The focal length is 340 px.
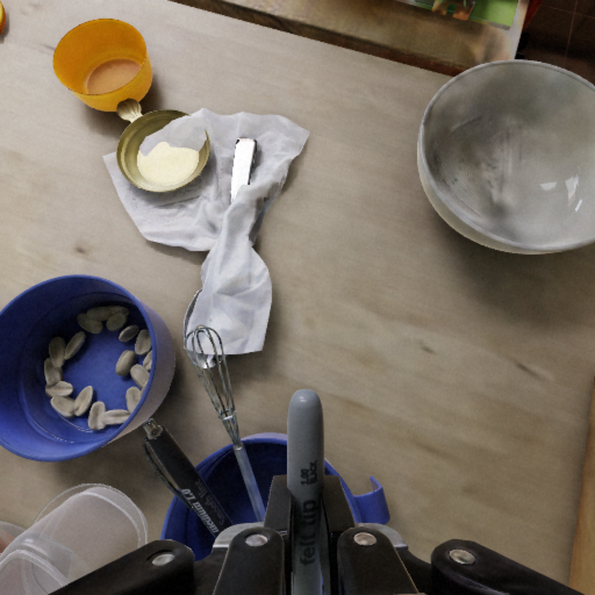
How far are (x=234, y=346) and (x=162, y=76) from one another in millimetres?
256

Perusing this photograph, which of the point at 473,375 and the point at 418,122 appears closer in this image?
the point at 473,375

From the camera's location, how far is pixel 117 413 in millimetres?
230

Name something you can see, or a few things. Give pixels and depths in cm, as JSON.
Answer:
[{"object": "whisk", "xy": [246, 475], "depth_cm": 18.5}, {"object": "orange container", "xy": [97, 50], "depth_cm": 29.8}, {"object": "seed", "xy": [129, 358], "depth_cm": 23.5}, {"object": "black pen", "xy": [163, 441], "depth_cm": 16.3}, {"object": "bowl", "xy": [530, 181], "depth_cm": 26.3}, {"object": "blue container", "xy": [23, 414], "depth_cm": 21.3}]

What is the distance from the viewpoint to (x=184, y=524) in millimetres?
199

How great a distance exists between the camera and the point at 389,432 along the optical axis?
0.763ft

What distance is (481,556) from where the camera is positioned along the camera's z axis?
0.217ft

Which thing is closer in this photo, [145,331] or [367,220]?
[145,331]

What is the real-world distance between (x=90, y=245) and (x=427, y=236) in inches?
10.47

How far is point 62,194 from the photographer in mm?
275

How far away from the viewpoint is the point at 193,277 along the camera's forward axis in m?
0.259

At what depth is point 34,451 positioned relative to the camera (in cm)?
19.0

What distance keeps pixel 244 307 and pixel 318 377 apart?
0.073 metres

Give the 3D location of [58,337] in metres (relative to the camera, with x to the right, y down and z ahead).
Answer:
(-0.170, 0.029, 0.239)

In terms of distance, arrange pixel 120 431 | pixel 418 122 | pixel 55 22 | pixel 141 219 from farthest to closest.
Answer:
pixel 55 22 → pixel 418 122 → pixel 141 219 → pixel 120 431

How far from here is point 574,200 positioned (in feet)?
0.806

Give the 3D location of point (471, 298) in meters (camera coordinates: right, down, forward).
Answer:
(0.131, 0.000, 0.253)

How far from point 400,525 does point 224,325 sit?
17.5cm
